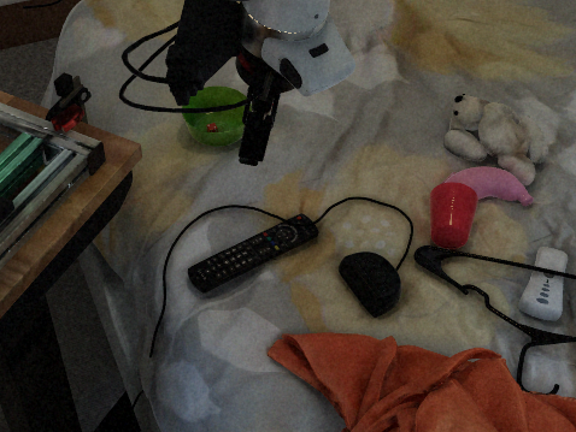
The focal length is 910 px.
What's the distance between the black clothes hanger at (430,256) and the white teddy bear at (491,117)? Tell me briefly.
Just about 0.30 meters.
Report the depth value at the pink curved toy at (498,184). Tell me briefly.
About 1.49 meters.
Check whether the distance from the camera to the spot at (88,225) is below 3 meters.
Yep.
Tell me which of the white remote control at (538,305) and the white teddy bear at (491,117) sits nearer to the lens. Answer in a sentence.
It's the white remote control.
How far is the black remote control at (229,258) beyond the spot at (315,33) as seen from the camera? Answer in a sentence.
The gap is 0.48 meters.
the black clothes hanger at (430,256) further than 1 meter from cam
Yep.
